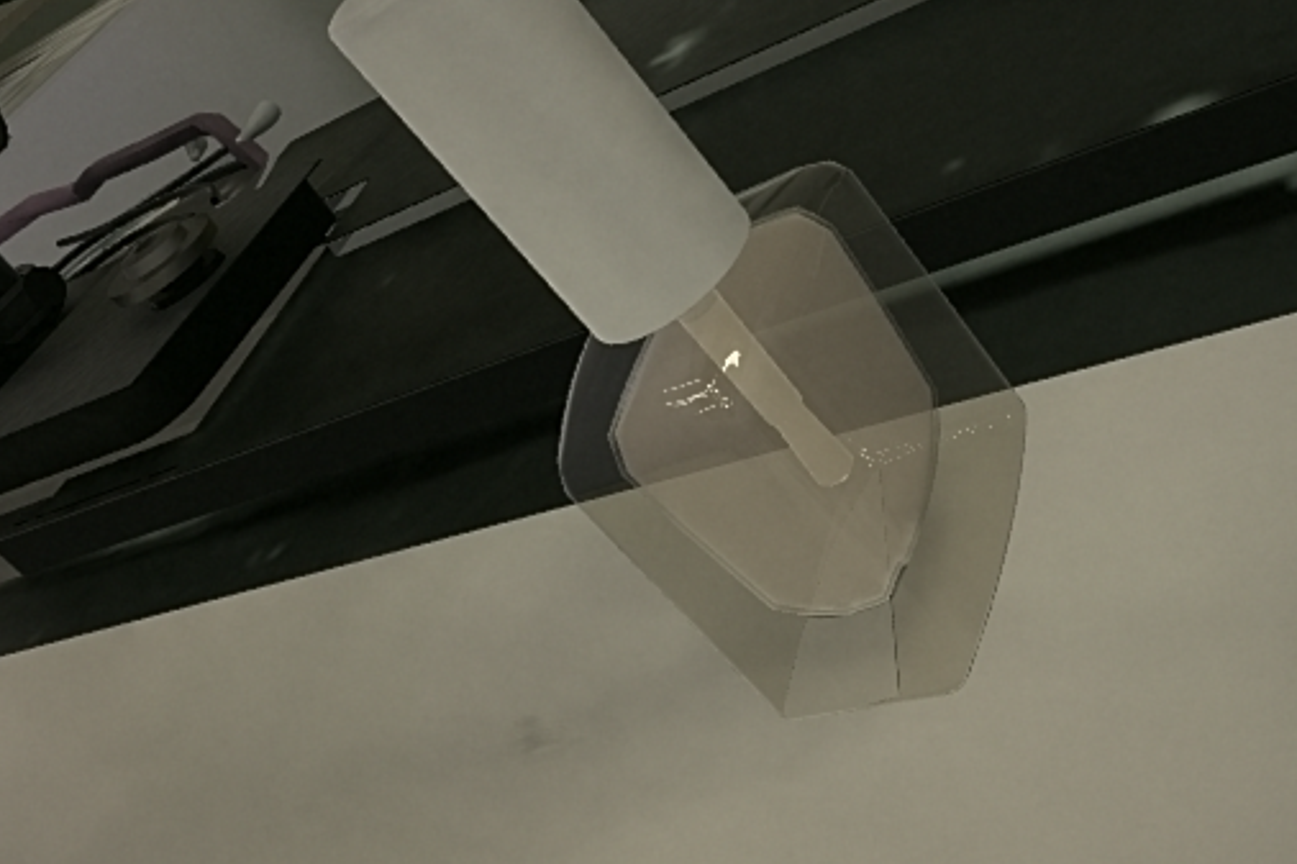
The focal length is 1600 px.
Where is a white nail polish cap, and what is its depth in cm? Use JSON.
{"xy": [647, 247], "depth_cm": 11.7}
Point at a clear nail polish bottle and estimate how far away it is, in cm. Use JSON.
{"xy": [883, 519], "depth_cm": 12.2}
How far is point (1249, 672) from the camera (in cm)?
11.3
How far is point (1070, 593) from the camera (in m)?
0.129
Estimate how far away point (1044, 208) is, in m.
0.183
